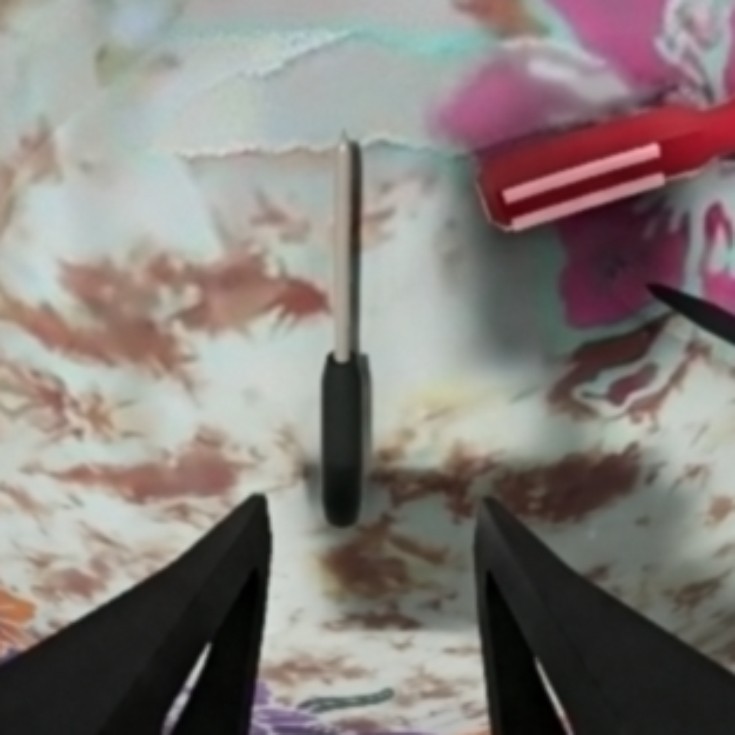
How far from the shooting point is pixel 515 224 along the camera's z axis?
0.085m

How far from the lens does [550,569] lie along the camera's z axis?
0.249ft

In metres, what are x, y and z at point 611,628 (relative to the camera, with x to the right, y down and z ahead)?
(0.029, 0.031, 0.059)

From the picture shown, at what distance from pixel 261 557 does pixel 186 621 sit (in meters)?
0.041

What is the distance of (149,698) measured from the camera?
5.2cm

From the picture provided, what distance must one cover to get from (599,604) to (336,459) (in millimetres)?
67

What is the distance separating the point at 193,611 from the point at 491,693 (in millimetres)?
57

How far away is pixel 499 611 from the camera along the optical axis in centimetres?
9.6

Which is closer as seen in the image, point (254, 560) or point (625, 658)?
point (625, 658)

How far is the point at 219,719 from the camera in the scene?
0.084m

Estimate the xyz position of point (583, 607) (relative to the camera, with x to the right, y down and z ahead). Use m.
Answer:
(0.027, 0.030, 0.065)

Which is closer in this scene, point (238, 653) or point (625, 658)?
point (625, 658)

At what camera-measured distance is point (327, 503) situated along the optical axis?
0.428 feet

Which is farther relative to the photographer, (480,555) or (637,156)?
(480,555)

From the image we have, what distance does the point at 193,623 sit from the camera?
0.218 feet

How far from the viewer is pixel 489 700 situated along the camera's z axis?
0.300 feet
